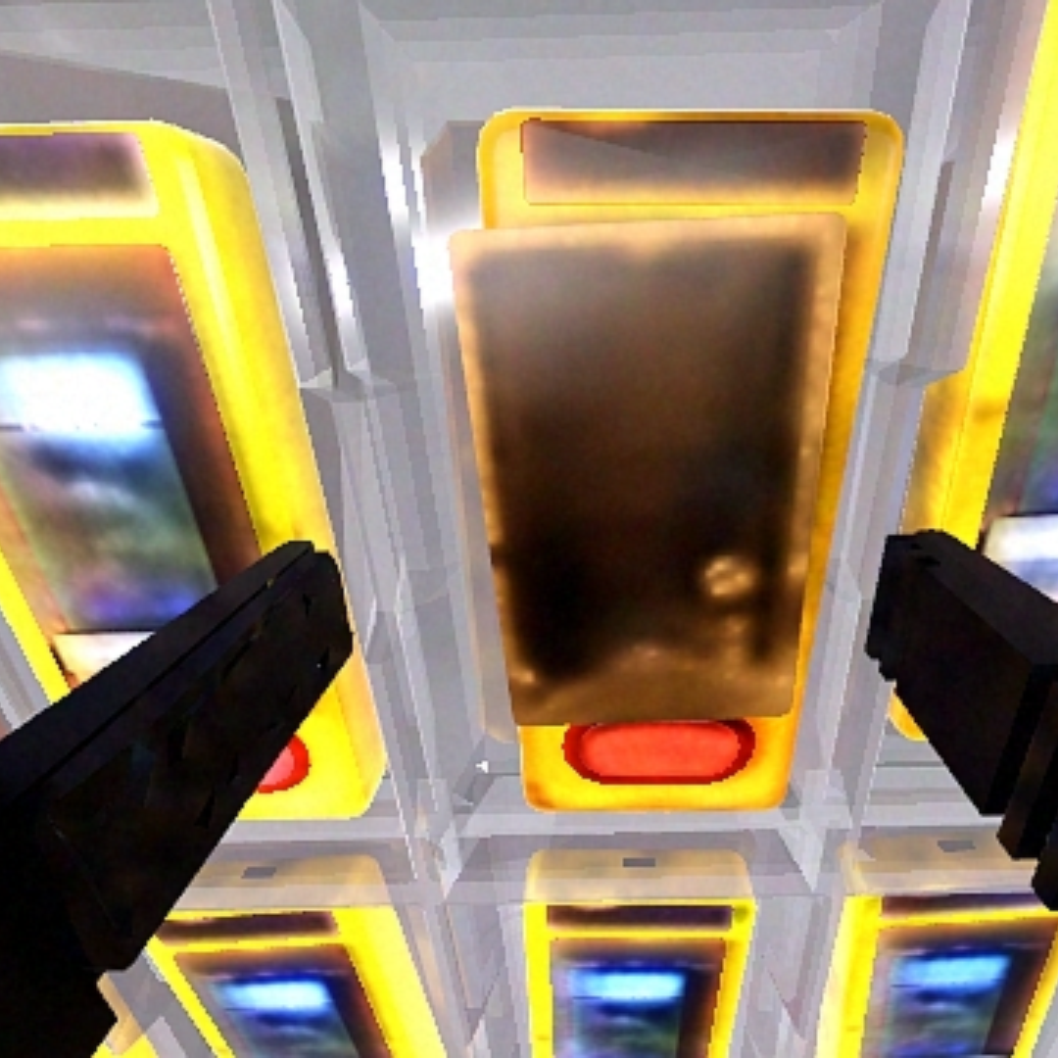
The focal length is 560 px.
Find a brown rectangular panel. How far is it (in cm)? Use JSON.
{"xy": [683, 351], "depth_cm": 8.2}
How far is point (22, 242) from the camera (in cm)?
7.8
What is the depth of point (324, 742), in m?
0.115
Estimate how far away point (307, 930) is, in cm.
13.8
